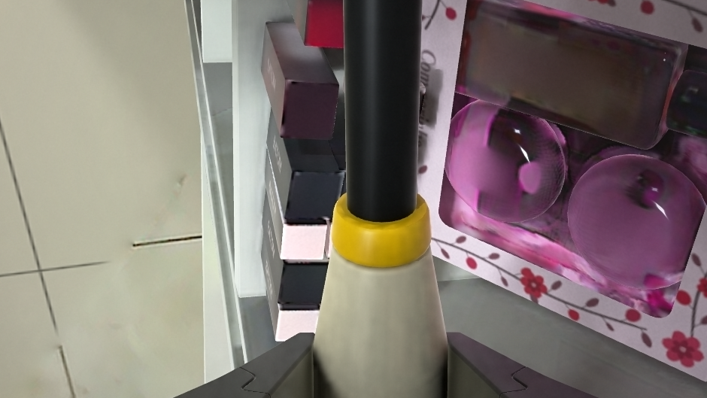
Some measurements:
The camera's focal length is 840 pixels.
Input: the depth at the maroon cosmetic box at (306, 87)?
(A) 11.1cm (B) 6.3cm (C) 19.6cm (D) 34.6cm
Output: (D)
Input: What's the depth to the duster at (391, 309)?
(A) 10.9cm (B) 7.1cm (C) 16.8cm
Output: (C)
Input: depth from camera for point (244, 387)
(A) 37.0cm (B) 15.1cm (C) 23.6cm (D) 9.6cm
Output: (B)
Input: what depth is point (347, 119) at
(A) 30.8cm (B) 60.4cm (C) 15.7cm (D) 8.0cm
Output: (C)
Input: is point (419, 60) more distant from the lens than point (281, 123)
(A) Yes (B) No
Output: (B)
